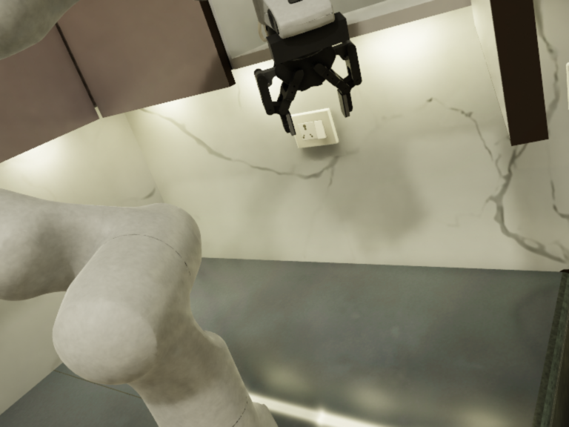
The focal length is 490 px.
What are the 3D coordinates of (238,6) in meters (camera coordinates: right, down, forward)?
(-0.084, -0.380, 0.902)

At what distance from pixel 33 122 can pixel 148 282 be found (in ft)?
2.373

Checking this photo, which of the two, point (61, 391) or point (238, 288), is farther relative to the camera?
point (238, 288)

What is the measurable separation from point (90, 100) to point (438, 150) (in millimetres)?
780

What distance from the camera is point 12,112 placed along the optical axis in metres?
0.974

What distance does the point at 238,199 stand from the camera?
146.6 cm

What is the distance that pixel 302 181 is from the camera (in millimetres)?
1303

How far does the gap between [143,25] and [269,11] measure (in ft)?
1.534

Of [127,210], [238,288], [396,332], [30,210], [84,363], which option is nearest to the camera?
[84,363]

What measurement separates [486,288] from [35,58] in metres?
1.074

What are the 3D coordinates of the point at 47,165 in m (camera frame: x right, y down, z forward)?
(-0.649, -0.131, 1.345)

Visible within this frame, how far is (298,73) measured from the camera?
2.099 feet

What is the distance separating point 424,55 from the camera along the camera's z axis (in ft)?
3.210

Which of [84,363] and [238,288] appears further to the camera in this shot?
[238,288]

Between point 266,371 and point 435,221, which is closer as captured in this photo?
point 266,371

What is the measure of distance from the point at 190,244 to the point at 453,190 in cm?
72.2

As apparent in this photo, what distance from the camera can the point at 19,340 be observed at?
50.20 inches

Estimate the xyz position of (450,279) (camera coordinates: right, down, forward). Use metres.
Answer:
(0.387, 0.153, 1.151)

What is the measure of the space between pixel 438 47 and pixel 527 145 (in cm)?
25.9

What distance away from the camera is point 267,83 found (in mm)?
648

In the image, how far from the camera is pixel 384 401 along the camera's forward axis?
887 mm

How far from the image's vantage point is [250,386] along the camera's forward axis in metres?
1.035

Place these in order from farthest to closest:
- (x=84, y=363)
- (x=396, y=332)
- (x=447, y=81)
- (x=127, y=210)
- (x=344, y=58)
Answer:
(x=396, y=332) → (x=447, y=81) → (x=344, y=58) → (x=127, y=210) → (x=84, y=363)
